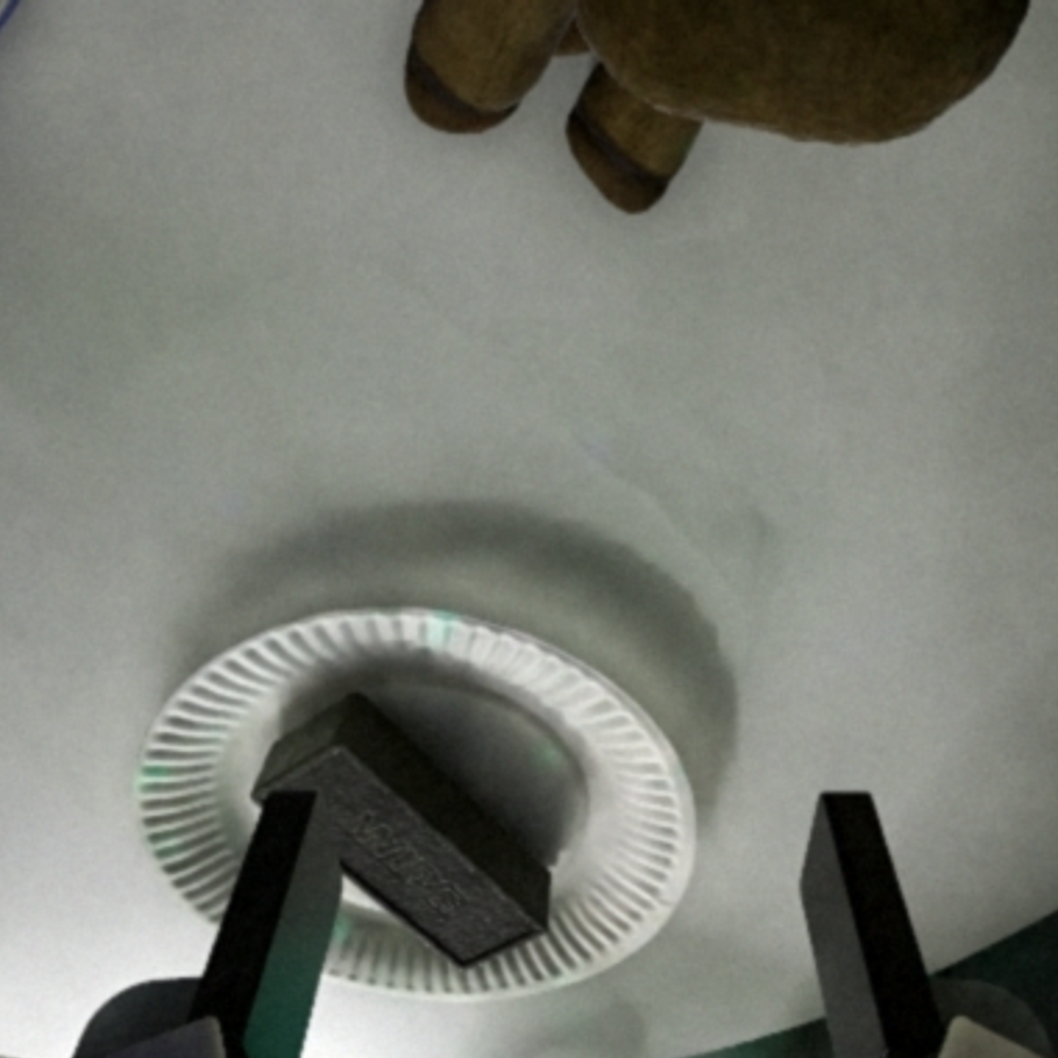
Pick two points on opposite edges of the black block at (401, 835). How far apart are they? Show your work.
Actual size ≈ 13.0 cm
Endpoints: (291, 732), (519, 946)
Apparent size = √((519 - 291)² + (946 - 732)²) = 313 px
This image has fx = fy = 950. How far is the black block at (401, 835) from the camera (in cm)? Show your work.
Distance = focal length × actual size / apparent size = 950 × 13.0 / 313 = 39.5 cm
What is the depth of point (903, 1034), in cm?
10.0
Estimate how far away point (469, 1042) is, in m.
0.504
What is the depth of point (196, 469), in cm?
31.0
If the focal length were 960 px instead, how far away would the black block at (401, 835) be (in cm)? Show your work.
Distance = focal length × actual size / apparent size = 960 × 13.0 / 313 = 39.9 cm
